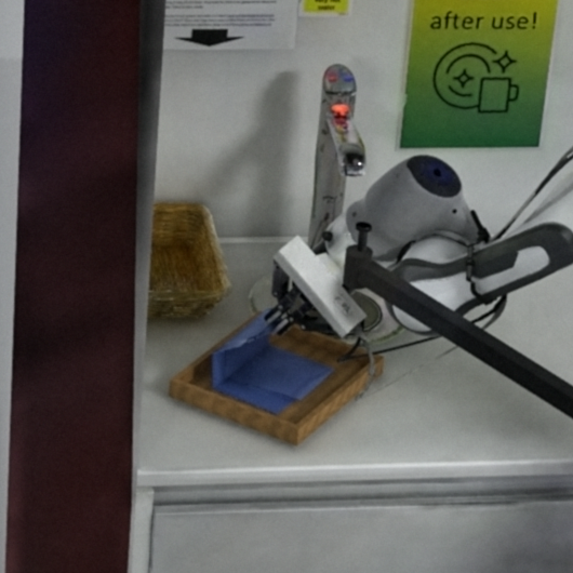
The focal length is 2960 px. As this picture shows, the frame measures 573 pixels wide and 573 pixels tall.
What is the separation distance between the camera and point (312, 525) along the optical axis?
12.129 ft

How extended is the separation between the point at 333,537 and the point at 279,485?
0.098 meters

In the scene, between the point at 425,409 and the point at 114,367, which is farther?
the point at 425,409

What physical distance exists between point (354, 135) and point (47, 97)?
25.73 inches

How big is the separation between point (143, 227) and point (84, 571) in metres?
0.486

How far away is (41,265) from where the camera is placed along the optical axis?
3.440 meters

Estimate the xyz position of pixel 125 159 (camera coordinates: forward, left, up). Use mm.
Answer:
(3392, 183, 145)

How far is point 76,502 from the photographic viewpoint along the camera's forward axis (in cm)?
361.5

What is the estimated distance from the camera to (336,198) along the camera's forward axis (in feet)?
13.105

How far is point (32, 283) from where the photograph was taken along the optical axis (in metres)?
3.450

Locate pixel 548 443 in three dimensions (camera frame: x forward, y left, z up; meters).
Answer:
(3.746, -0.333, -0.200)

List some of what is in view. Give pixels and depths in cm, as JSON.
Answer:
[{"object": "blue folded cloth", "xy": [248, 358], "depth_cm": 382.9}, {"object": "wooden tray wall", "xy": [269, 421], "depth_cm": 369.3}]

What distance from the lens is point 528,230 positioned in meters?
3.436

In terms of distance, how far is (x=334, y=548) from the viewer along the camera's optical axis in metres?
3.720

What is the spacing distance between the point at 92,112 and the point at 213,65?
66.9 centimetres

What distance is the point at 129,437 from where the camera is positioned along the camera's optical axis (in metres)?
3.583

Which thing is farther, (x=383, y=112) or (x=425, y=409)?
(x=383, y=112)
